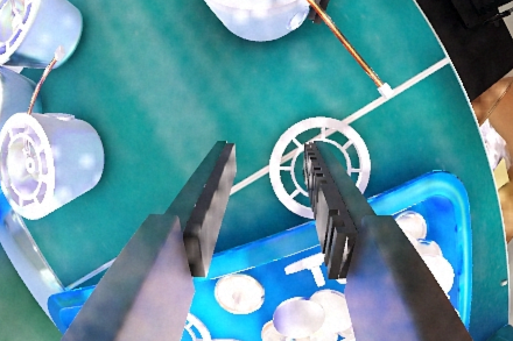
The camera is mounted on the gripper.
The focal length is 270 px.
- claw alignment to the white fan housing at (70, 162): 103 mm to the left, 8 mm down
- closer to TCP (the spot at pixel (25, 59)/the spot at pixel (247, 172)): The spot at pixel (247, 172)
- the white grille ring at (292, 130) lateral side relative to the gripper: Right
